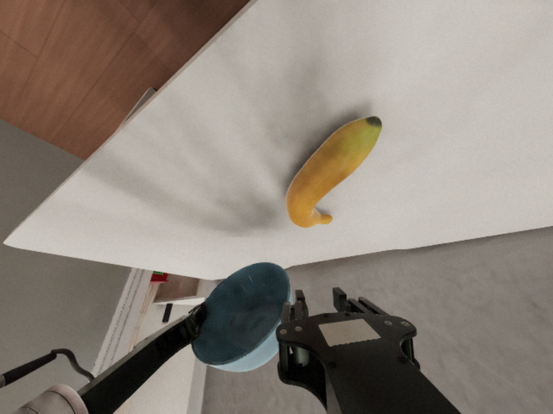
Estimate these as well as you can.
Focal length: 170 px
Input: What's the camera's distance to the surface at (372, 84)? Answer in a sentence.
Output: Its depth is about 13.3 centimeters.
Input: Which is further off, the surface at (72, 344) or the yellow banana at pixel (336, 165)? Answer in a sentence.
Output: That would be the surface at (72, 344).
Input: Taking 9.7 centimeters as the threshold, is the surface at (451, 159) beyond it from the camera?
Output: Yep
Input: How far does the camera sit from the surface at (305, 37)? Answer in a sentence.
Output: That's 10.9 centimeters.
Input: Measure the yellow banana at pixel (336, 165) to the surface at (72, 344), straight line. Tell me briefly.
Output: Approximately 148.7 centimeters.
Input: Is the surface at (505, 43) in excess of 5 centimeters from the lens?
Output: Yep
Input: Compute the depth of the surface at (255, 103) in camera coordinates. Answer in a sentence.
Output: It's roughly 14.1 centimeters from the lens.
